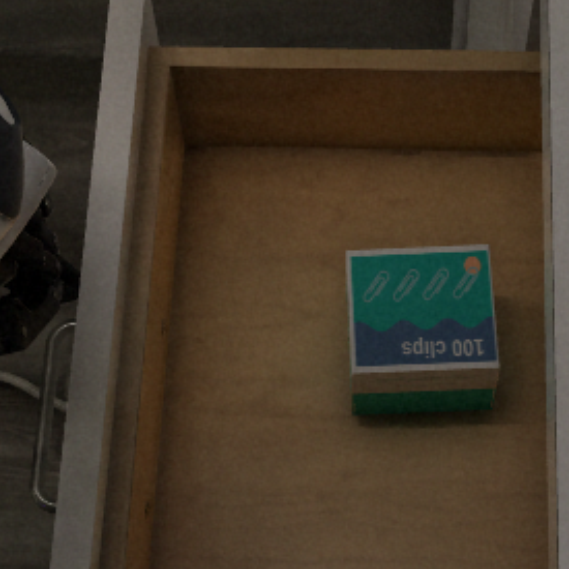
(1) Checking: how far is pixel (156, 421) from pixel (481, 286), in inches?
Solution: About 7.1 in, straight-line.
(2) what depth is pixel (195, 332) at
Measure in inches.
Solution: Roughly 37.4 in.
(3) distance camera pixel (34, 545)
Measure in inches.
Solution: Close to 64.7 in.
